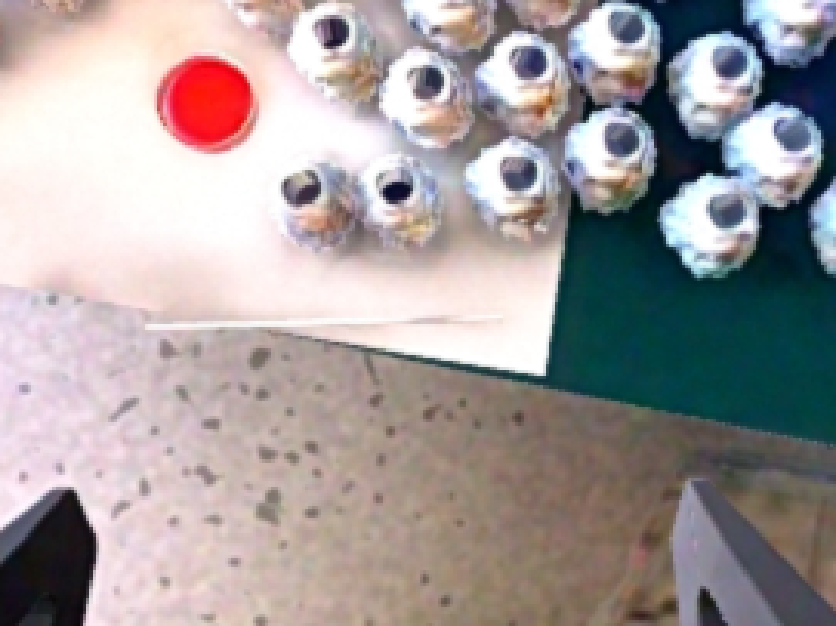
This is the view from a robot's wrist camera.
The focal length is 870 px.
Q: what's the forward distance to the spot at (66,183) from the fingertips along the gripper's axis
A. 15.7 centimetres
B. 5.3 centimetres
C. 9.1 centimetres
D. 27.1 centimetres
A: D
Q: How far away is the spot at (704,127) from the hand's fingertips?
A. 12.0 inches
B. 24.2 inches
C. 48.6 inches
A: A
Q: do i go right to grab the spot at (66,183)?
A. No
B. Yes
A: A
